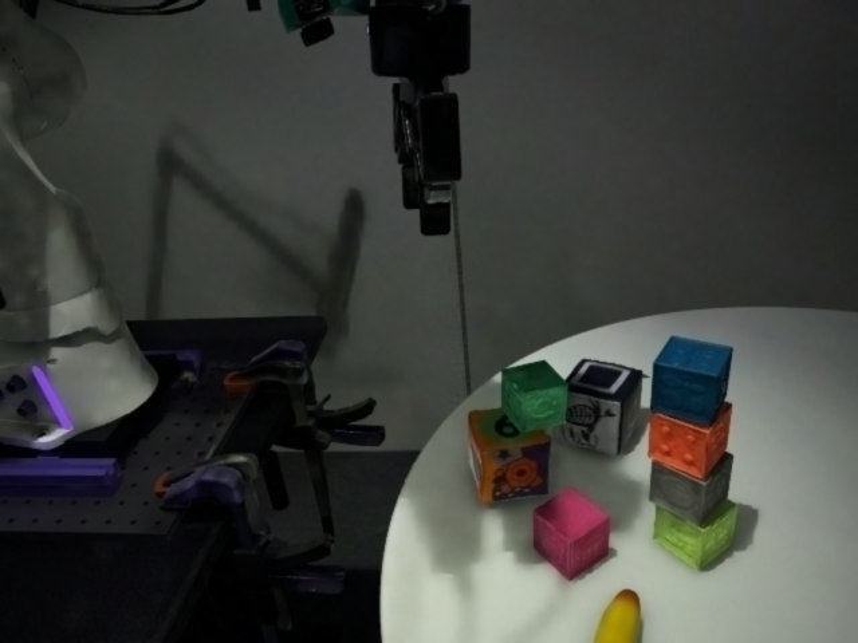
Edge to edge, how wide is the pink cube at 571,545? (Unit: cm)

That'd be about 8.1 centimetres.

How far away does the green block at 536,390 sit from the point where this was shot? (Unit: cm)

It's about 71.5 centimetres away.

